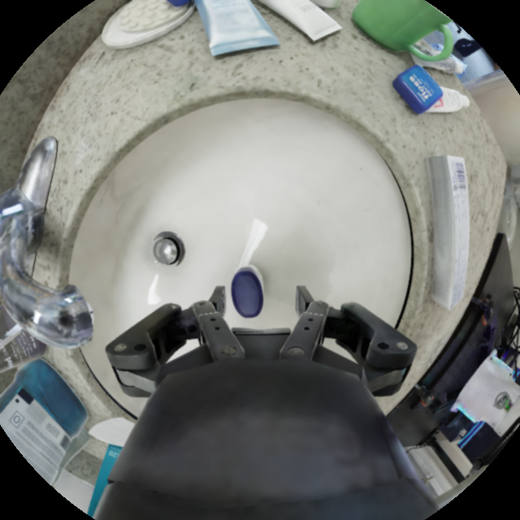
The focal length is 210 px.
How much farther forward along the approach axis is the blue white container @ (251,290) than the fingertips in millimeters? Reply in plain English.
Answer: The gripper's remaining advance to be level with the blue white container @ (251,290) is 51 mm.
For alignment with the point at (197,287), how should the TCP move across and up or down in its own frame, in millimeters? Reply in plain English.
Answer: Aligning the claw with the point at (197,287) in the gripper's own frame takes 89 mm left and 31 mm down.
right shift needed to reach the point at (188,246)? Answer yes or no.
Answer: No
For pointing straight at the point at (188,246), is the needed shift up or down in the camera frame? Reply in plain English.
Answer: The gripper, to aim squarely at the point at (188,246), must move in the image up.
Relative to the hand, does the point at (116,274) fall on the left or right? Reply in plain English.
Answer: In this image, the point at (116,274) sits on the gripper's left.
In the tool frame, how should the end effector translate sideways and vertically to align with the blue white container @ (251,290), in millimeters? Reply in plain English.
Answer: In the gripper's frame, pointing the fingers straight at the blue white container @ (251,290) calls for a shift of 10 mm left and 14 mm down.
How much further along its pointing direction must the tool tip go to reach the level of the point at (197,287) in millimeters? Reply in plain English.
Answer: The forward offset of the point at (197,287) from the gripper's fingertips along the tool axis is 107 mm.
